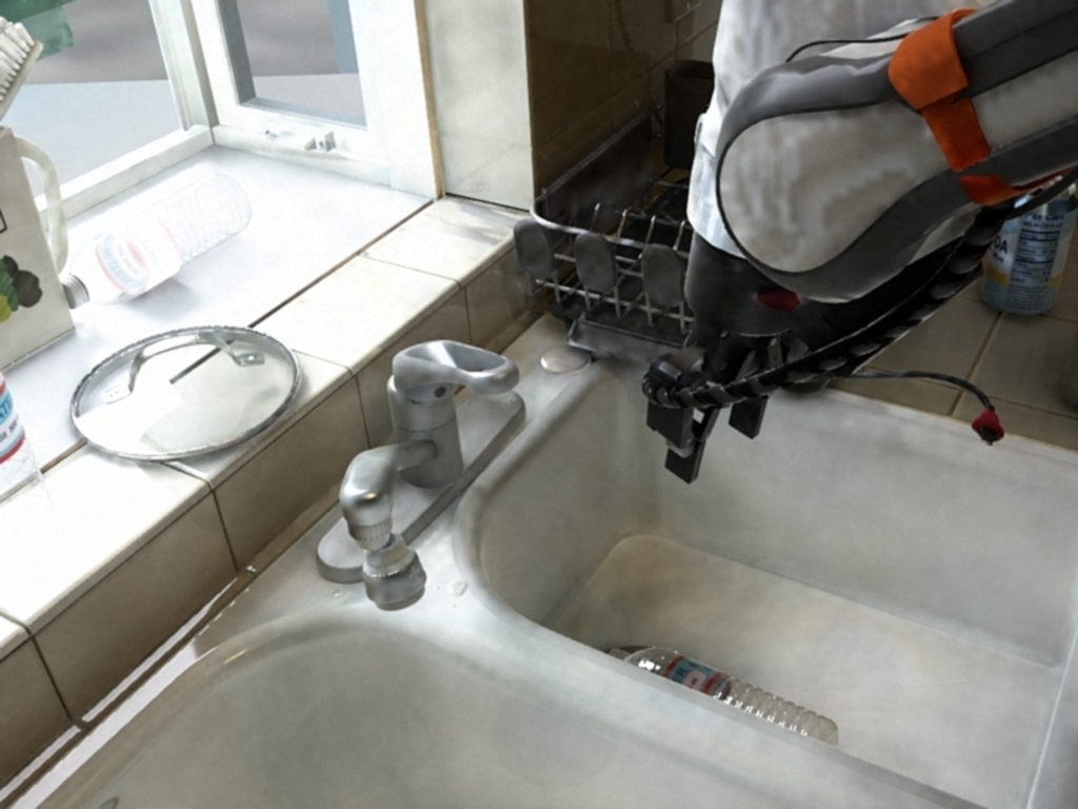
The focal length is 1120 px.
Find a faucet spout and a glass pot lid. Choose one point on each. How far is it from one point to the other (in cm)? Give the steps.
Faucet spout: at (400, 588), depth ≈ 61.7 cm
Glass pot lid: at (121, 408), depth ≈ 81.5 cm
Difference across the image ≈ 24.8 cm
Depth difference = 81.5 - 61.7 = 19.8 cm
Distance = √(difference across the image² + depth difference²) = √(24.8² + 19.8²) = 31.7 cm
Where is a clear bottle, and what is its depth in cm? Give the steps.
Position in the image: (153, 251)
Edge pixels: (137, 212), (171, 275)
Span in the image = √((171 - 137)² + (275 - 212)²) = 72 px
True span ≈ 6.0 cm
Depth = focal length · true span / span in the image = 1120 · 6.0 / 72 = 93.3 cm
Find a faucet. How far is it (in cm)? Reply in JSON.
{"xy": [421, 385], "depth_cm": 80.8}
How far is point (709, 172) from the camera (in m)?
0.587
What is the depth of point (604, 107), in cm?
113.1
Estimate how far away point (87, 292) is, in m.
0.924
